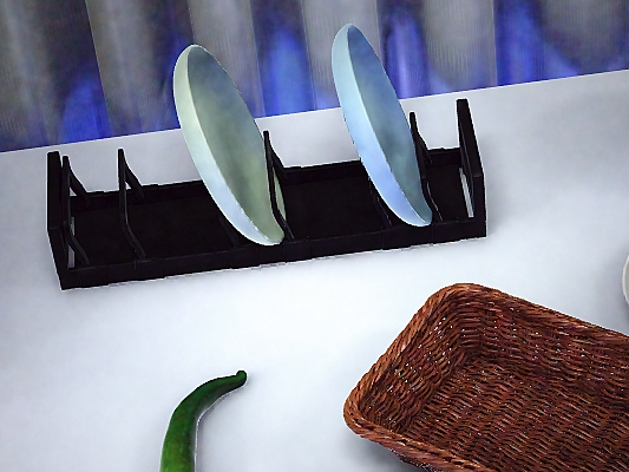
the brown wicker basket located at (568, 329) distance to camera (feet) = 6
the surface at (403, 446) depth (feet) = 6
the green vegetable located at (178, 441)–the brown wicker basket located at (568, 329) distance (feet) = 1
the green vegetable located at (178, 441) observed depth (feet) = 6
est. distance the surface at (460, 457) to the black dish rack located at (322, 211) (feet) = 1
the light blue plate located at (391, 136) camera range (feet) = 7
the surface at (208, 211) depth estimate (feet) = 7
